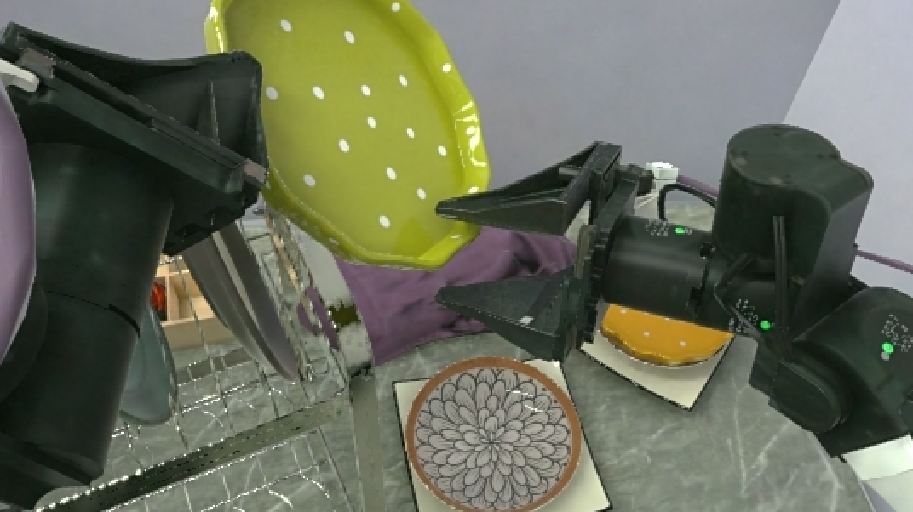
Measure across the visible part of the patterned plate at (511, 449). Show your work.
Physical span ≈ 20.5 cm
Opposite edges: (405, 438), (582, 438)
Apparent span = 582 − 405 = 177 px
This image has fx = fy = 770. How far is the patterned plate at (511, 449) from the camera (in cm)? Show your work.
Distance = focal length × physical span / apparent span = 770 × 20.5 / 177 = 89.2 cm
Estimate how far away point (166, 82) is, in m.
0.31
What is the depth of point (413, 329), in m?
0.99
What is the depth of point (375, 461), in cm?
63.8
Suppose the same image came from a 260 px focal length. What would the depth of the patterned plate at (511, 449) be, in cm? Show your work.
Distance = focal length × physical span / apparent span = 260 × 20.5 / 177 = 30.1 cm
